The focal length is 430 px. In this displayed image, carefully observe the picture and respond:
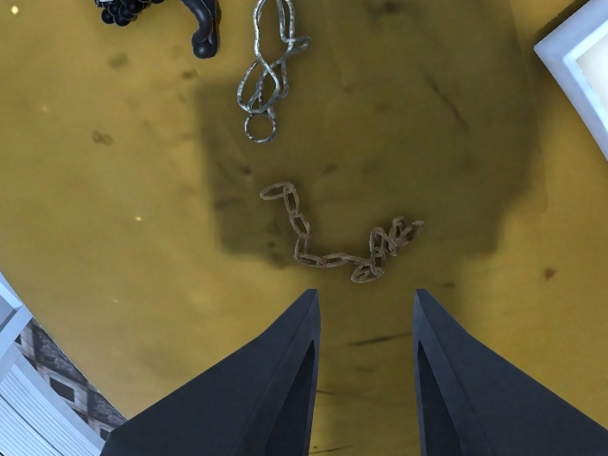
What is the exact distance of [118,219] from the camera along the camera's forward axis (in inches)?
6.81

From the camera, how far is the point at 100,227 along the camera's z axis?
17.7cm

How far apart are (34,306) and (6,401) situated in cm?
124.1

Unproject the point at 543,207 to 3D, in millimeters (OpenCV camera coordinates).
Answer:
(91, -9, 145)

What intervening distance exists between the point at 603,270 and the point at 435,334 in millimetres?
127

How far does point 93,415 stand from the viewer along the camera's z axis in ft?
4.045

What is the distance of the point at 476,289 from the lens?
0.168 metres

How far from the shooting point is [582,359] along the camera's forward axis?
182 mm

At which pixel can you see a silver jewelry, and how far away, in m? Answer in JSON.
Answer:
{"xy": [269, 108], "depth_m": 0.139}

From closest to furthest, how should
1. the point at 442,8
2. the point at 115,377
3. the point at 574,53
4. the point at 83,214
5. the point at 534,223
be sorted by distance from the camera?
the point at 574,53 < the point at 442,8 < the point at 534,223 < the point at 83,214 < the point at 115,377

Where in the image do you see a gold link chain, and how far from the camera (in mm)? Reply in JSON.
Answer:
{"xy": [358, 271], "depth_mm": 166}

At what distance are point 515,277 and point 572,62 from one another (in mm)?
97

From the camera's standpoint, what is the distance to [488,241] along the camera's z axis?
156 millimetres

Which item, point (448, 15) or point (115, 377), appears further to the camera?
point (115, 377)

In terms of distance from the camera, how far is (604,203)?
139 millimetres

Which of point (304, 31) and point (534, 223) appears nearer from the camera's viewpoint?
point (304, 31)

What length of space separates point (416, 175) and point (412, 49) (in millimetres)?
45

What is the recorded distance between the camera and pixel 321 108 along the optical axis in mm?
139

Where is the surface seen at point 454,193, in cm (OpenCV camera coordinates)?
(5.5, -1.3, 14.8)
